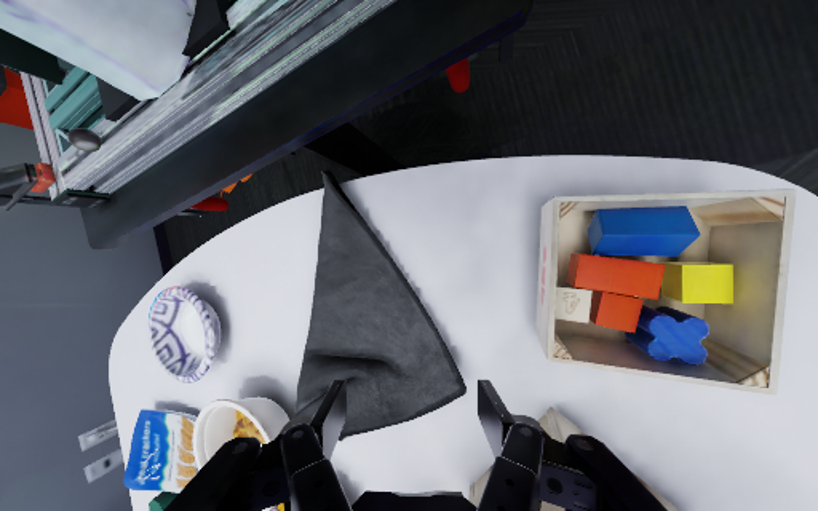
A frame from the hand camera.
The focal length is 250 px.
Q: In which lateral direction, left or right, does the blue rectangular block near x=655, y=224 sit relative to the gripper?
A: I'd say right.
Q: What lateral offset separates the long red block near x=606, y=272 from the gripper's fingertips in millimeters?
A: About 163 mm right.
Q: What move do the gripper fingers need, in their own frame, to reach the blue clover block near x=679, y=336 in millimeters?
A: Approximately 203 mm right, 15 mm up and 40 mm forward.
